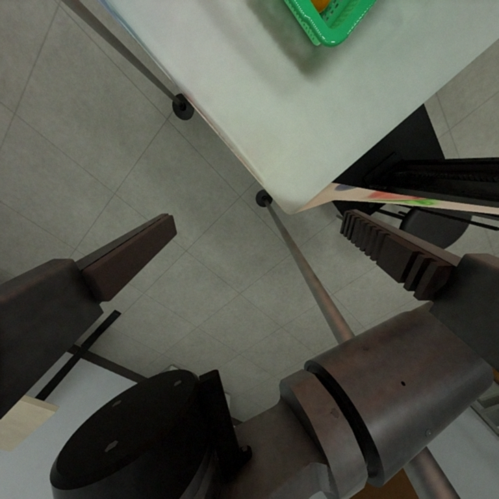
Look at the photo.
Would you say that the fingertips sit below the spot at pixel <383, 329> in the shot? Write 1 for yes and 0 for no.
0
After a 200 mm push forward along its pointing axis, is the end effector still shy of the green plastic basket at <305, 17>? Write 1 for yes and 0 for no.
1
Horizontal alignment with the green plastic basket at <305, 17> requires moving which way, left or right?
Right
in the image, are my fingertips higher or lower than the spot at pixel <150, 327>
Higher
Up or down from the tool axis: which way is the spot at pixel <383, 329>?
Down
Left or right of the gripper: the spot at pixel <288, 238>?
Right
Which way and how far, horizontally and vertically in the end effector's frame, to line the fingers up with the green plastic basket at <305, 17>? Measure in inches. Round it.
Right 3 in, then up 9 in
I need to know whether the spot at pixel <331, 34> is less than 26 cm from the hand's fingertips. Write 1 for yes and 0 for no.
0
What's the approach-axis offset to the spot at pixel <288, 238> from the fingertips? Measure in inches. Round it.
About 15 in
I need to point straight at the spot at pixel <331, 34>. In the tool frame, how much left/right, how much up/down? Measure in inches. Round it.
Right 5 in, then up 8 in
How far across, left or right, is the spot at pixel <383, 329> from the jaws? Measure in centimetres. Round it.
Right 11 cm
